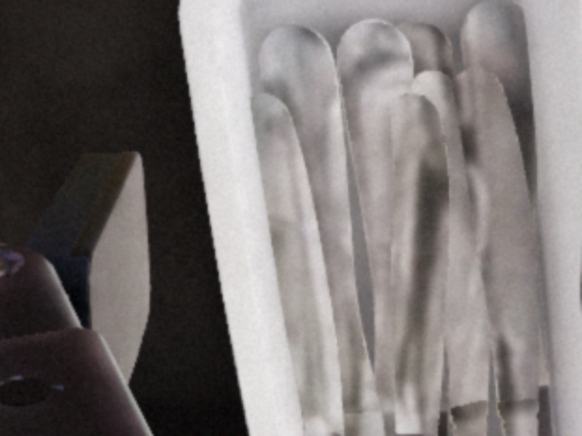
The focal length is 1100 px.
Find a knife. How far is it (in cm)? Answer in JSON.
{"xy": [504, 219], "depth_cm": 31.3}
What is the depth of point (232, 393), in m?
0.335
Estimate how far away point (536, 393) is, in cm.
32.7
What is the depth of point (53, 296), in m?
0.084
